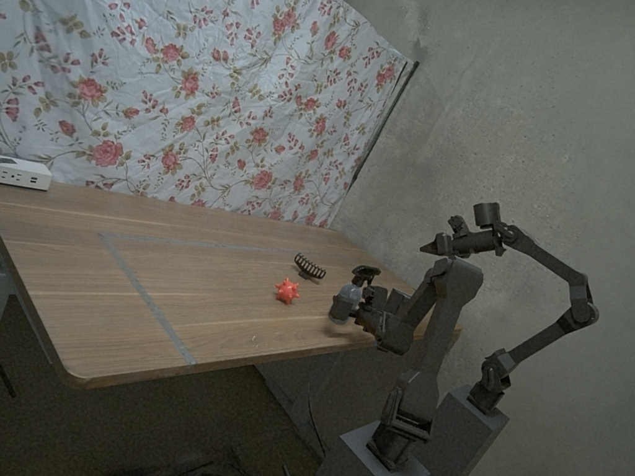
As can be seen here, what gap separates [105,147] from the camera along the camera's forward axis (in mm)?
1335

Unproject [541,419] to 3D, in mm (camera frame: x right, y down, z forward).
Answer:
(773, 627, 1662)

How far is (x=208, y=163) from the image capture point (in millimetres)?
1613

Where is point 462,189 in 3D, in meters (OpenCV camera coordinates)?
(0.581, -0.195, 1.928)

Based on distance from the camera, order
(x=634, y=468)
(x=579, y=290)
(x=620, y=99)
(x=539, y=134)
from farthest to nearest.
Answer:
(x=539, y=134) > (x=620, y=99) > (x=634, y=468) > (x=579, y=290)

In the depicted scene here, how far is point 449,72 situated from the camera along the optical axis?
201.7 centimetres

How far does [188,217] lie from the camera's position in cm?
151.2

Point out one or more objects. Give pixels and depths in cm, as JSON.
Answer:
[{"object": "white power strip box", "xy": [23, 174], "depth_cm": 115.4}, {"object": "black hair clip", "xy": [306, 273], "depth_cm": 152.5}, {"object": "red spiky ball", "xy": [286, 289], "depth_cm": 127.2}]

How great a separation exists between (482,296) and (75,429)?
154.9cm

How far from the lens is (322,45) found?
168.3cm

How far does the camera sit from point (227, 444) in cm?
196.0

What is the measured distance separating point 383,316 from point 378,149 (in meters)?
1.24

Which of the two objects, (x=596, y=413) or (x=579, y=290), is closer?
(x=579, y=290)

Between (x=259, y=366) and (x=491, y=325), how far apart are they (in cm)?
124.8

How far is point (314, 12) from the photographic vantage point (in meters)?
1.60

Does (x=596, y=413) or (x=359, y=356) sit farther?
(x=359, y=356)

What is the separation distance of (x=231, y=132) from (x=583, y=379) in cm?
143.2

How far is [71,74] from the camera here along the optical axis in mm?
1189
